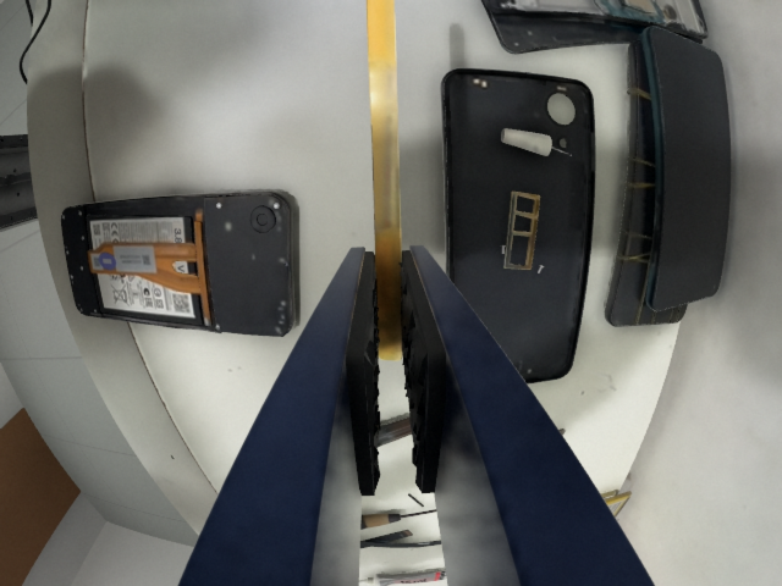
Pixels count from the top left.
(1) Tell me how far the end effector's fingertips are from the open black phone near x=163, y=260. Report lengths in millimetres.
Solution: 136 mm
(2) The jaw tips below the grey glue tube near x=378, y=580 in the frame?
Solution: no
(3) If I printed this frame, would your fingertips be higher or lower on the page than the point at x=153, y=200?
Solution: lower
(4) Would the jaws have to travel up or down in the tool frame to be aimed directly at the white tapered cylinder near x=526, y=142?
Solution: up
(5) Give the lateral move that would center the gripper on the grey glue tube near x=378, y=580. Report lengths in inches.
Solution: left by 0.4 in
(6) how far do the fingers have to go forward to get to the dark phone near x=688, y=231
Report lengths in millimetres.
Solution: 57 mm
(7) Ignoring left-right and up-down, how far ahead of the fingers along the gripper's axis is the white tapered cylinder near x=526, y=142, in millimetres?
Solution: 66 mm
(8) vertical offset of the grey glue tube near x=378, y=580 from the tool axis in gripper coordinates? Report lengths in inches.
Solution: down by 13.5 in
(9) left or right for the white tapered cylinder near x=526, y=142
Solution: right
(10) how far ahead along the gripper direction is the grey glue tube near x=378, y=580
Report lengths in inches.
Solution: 2.6 in
